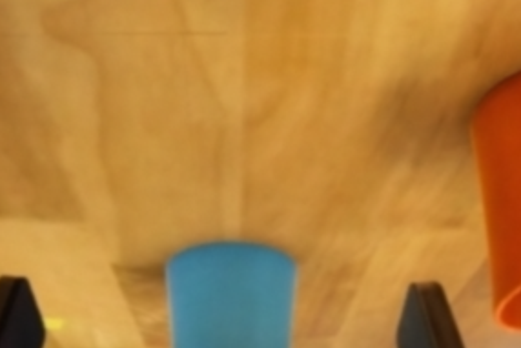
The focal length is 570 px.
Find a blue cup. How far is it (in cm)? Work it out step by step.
Pixel: (255, 323)
Edge pixels: (171, 331), (291, 331)
Apparent size = 291 − 171 = 120 px
Actual size ≈ 6.4 cm
Distance = focal length × actual size ÷ apparent size = 570 × 6.4 ÷ 120 = 30.4 cm
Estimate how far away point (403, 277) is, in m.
0.343
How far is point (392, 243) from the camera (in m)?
0.307
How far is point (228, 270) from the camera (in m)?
0.291
